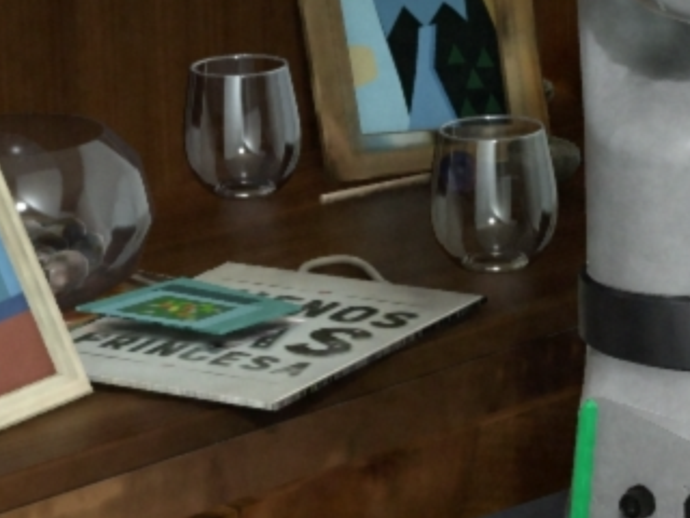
Question: For this image, determine the depth of the stemless glass seen at (233, 137).
Answer: Approximately 251 centimeters.

Question: i need the depth for the teal card seen at (141, 305)
Answer: Approximately 221 centimeters.

Question: Tell me which of the point at (484, 104) and the point at (363, 326) sits nearer to the lens.
Answer: The point at (363, 326).

Question: Depth reading at the point at (46, 352)?
Answer: Approximately 210 centimeters.

Question: At what distance from the camera does the point at (268, 406) appear?
Answer: Approximately 205 centimeters.

Question: Which is at a greater distance from the camera, the point at (641, 104) or the point at (76, 398)?
Answer: The point at (76, 398).

